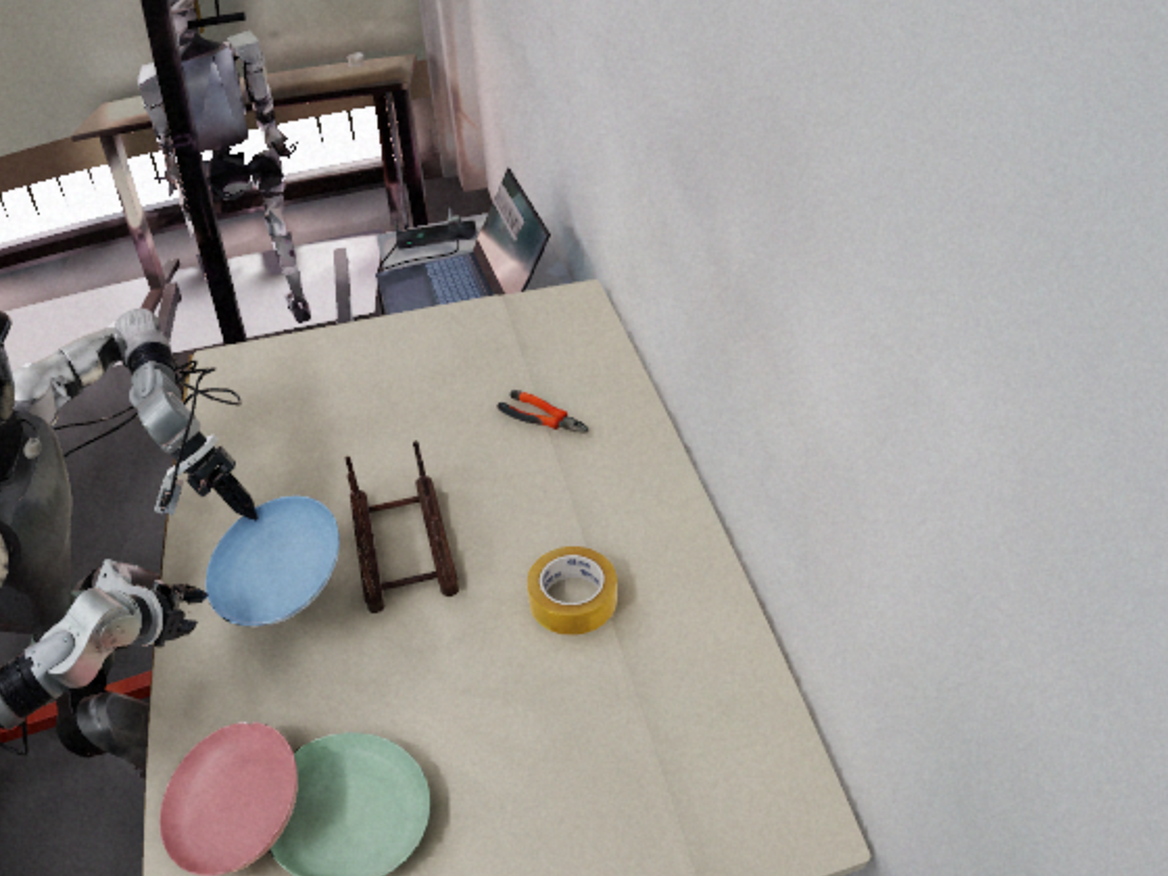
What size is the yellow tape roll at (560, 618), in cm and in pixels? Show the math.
Real size ≈ 11.0 cm
Edge pixels: (528, 591), (616, 591)
Size in pixels = 616 − 528 = 88 px
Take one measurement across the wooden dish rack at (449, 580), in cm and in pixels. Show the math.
Real size ≈ 11.3 cm
Edge pixels: (355, 537), (441, 516)
Size in pixels = √((441 − 355)² + (537 − 516)²) = 89 px
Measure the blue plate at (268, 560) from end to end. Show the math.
Real size ≈ 19.3 cm
Edge pixels: (219, 617), (327, 509)
Size in pixels = √((327 − 219)² + (617 − 509)²) = 153 px
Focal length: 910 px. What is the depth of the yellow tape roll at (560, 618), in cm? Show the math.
Distance from the camera = focal length × real size / size in pixels = 910 × 11.0 / 88 = 113.8 cm
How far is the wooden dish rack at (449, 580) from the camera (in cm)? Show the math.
Distance from the camera = focal length × real size / size in pixels = 910 × 11.3 / 89 = 115.5 cm
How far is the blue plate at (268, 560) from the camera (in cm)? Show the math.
Distance from the camera = focal length × real size / size in pixels = 910 × 19.3 / 153 = 114.8 cm
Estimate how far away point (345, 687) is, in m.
1.079
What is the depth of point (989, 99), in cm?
49.2
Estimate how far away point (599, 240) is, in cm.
169.8
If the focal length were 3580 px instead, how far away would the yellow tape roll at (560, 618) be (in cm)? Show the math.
Distance from the camera = focal length × real size / size in pixels = 3580 × 11.0 / 88 = 447.5 cm
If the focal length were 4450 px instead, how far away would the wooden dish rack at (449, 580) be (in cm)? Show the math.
Distance from the camera = focal length × real size / size in pixels = 4450 × 11.3 / 89 = 565.0 cm
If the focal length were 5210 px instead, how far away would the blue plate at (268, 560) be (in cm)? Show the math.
Distance from the camera = focal length × real size / size in pixels = 5210 × 19.3 / 153 = 657.2 cm
